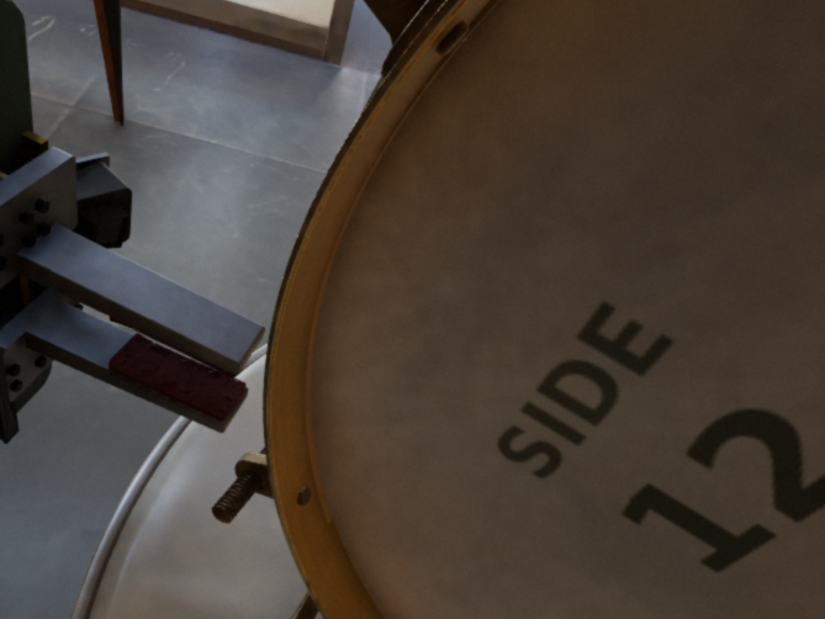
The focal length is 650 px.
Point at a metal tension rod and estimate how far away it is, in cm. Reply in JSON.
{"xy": [239, 491], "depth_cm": 17.5}
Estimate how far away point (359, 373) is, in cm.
15.0
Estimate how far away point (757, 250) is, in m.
0.097
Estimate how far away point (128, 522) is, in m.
0.264
